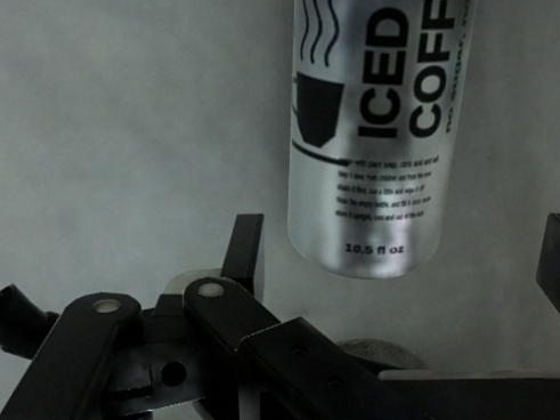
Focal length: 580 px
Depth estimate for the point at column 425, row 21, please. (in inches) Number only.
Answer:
6.4
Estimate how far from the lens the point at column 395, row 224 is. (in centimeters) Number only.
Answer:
19.0
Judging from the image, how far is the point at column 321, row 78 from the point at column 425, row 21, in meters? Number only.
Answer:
0.035
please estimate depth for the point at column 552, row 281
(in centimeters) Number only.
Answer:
15.0
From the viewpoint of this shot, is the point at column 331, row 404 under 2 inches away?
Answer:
nope
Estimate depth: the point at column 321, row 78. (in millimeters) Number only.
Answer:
178
